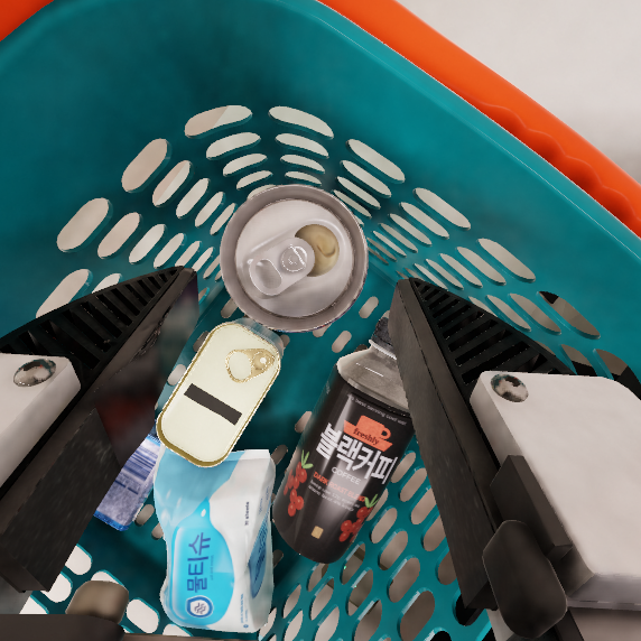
For the fingertips to be even with the rectangular tin can at (185, 417), the arm must advance 3cm.
The side offset from the fingertips to the rectangular tin can at (185, 417) works out to 8cm left.
The along-axis distance from the fingertips to the point at (285, 491) works out to 1cm.
